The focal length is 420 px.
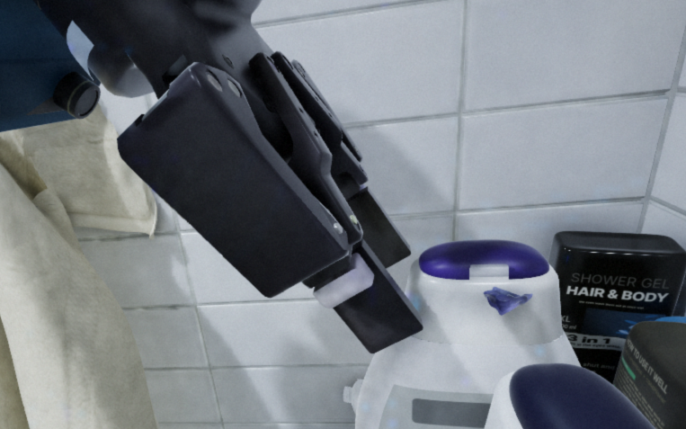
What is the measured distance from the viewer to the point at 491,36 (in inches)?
12.12

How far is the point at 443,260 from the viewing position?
0.541 ft

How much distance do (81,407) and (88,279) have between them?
8.7 cm

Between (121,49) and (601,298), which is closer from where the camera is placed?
(121,49)

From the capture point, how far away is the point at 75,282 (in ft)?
0.864

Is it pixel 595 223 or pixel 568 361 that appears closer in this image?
pixel 568 361

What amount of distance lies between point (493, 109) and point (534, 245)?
11.5 centimetres

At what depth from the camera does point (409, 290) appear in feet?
0.569

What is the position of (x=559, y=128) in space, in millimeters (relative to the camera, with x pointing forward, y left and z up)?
(331, -146, 58)

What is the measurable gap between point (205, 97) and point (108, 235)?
31.6 centimetres

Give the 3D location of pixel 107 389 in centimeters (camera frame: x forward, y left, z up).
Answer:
(25.9, 16.2, -12.1)

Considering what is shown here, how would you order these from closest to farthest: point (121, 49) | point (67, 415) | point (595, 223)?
point (121, 49)
point (67, 415)
point (595, 223)

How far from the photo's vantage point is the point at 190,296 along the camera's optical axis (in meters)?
0.368

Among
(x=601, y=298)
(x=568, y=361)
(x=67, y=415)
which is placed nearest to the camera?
(x=568, y=361)

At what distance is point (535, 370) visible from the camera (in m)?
0.108

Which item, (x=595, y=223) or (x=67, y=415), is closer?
(x=67, y=415)

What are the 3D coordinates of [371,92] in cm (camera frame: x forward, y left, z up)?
(31.6, -1.6, 8.5)

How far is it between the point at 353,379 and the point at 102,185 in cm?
28.6

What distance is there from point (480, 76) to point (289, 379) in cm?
30.7

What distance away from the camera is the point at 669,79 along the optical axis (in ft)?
1.061

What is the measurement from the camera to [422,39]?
30.6cm

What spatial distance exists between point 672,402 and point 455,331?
0.142 metres

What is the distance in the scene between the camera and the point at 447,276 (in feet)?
0.534
